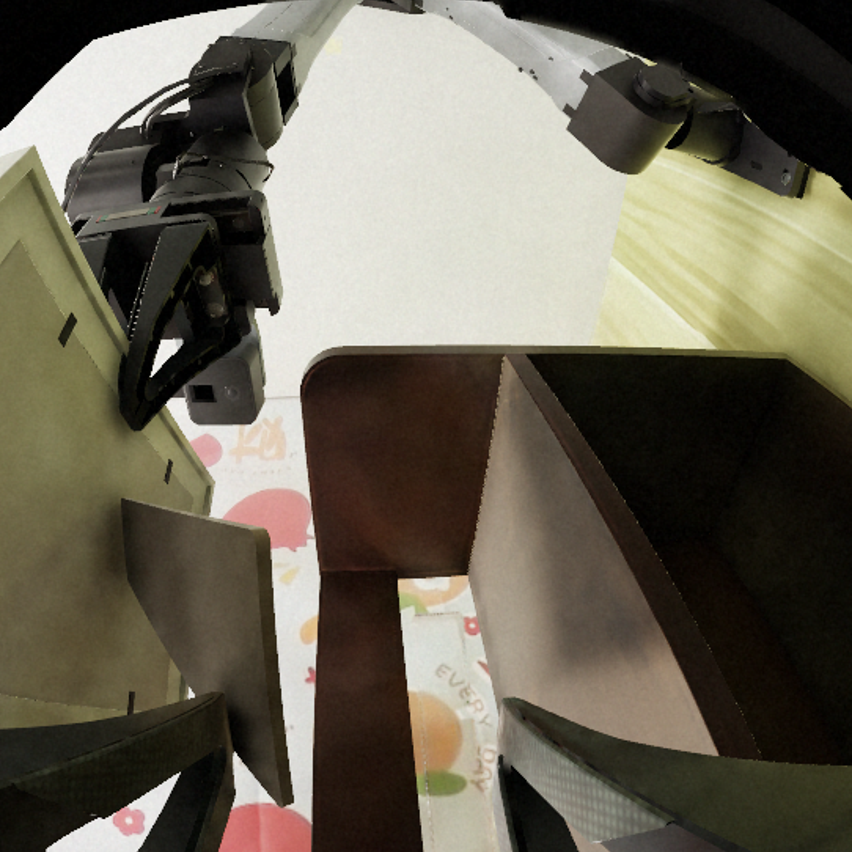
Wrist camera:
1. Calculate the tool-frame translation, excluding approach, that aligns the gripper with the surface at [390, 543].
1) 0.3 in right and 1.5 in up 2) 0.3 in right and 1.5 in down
2
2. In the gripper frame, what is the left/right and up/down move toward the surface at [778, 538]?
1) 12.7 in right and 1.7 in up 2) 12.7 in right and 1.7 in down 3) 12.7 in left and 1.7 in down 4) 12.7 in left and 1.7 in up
2
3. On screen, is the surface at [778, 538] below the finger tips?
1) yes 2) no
2
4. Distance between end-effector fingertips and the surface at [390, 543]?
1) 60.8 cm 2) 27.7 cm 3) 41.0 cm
2
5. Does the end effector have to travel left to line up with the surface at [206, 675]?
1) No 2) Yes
2
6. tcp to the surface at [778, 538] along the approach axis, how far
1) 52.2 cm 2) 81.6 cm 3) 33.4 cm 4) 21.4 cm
4
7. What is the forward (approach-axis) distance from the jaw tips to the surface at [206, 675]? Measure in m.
0.008 m
